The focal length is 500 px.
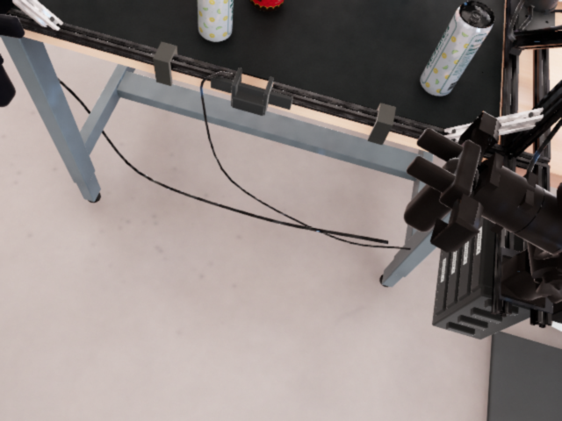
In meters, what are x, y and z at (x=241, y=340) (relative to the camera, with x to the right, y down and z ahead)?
(-0.115, 0.382, 1.456)

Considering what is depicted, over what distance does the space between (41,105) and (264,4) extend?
23.72 inches

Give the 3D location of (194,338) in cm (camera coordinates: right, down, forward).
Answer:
(-25.1, 37.4, 144.1)

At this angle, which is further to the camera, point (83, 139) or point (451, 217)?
point (83, 139)

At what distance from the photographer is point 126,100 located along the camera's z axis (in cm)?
178.6

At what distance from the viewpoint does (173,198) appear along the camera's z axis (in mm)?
1635

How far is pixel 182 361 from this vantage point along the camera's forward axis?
1409mm

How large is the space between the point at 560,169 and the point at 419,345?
84.6cm

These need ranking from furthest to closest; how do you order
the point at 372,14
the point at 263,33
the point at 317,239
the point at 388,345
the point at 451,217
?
the point at 317,239, the point at 388,345, the point at 372,14, the point at 263,33, the point at 451,217

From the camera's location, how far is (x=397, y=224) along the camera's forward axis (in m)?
1.69

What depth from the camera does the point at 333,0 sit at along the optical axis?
0.93 meters

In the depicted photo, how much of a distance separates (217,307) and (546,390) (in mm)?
1016

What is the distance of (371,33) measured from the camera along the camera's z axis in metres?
0.90

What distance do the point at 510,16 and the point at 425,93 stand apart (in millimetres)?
270

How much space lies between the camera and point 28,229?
1528mm

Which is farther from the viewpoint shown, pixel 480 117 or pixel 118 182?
pixel 118 182

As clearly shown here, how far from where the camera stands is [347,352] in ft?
4.85

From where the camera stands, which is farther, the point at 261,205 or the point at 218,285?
the point at 261,205

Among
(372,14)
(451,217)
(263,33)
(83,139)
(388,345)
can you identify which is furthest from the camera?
(388,345)

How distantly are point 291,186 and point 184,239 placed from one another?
406 mm

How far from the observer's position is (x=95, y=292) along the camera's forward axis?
4.811ft

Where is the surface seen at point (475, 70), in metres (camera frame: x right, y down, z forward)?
(0.349, -0.251, 0.891)

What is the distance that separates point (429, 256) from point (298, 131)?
24.08 inches
